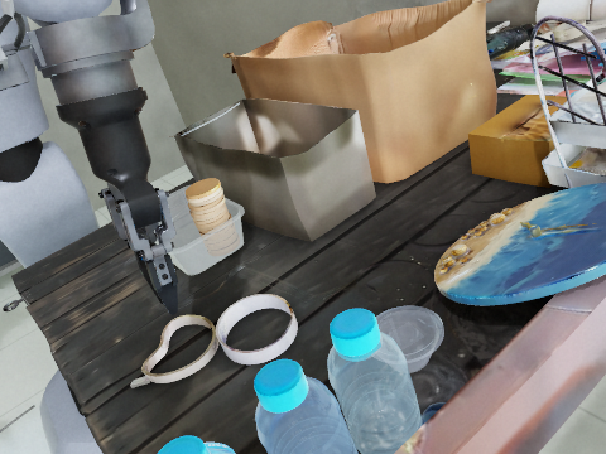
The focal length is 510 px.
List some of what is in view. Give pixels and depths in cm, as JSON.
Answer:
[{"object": "grey bin", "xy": [311, 154], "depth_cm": 60.3}, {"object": "tape ring", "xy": [239, 313], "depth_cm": 56.1}, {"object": "blue beach clock", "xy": [564, 251], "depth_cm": 40.9}, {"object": "loop band", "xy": [172, 324], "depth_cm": 57.6}]

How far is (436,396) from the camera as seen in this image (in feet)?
1.35

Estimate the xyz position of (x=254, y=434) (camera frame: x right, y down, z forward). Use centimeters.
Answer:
(-4.1, 17.5, 42.9)

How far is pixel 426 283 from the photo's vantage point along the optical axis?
532 millimetres

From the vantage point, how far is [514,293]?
39.1 cm

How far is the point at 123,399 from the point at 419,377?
292mm

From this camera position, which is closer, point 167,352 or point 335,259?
point 167,352

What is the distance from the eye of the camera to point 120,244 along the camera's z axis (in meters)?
0.81

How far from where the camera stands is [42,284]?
76.6cm

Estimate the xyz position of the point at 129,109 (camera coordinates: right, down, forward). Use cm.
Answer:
(-13.7, -9.3, 40.2)

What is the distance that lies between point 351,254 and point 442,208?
0.439 feet

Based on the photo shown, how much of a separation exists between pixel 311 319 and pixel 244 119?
17.69 inches

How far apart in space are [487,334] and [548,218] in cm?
12.9

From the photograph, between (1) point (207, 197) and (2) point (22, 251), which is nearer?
(1) point (207, 197)

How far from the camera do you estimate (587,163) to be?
0.56 metres

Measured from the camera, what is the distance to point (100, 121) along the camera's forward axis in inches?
15.60

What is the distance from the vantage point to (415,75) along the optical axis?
0.67 meters

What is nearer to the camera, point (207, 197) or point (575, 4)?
point (207, 197)
